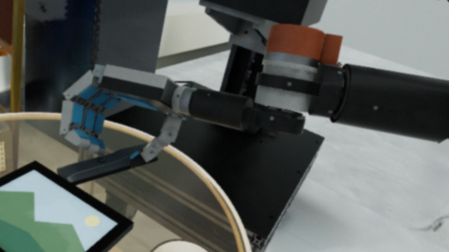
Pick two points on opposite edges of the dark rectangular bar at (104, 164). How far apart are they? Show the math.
Physical size ≈ 3.7 cm
Edges: (102, 155), (107, 175)
Size in the image = √((107 − 102)² + (175 − 155)²) = 21 px
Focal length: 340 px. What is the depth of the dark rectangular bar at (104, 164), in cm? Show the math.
Distance = focal length × physical size / size in the image = 340 × 3.7 / 21 = 59.9 cm
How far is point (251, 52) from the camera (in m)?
0.977
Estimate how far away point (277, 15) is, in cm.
65.6
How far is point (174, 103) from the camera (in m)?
0.505
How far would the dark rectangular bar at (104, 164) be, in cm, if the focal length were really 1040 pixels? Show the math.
Distance = focal length × physical size / size in the image = 1040 × 3.7 / 21 = 183.2 cm
